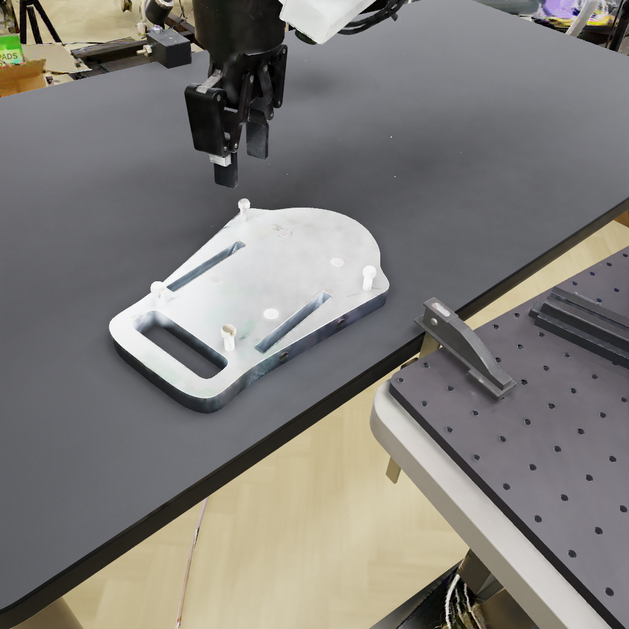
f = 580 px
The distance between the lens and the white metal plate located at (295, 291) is 21.3in.
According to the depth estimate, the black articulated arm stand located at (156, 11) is 35.7in from the camera.
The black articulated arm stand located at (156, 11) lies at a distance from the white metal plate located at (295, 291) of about 24.6in.
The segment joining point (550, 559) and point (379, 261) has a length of 11.9in.
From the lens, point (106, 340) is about 20.1in away.
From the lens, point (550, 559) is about 15.9in away.
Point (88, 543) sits 15.1in from the camera.
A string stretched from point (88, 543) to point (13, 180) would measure 18.7in.
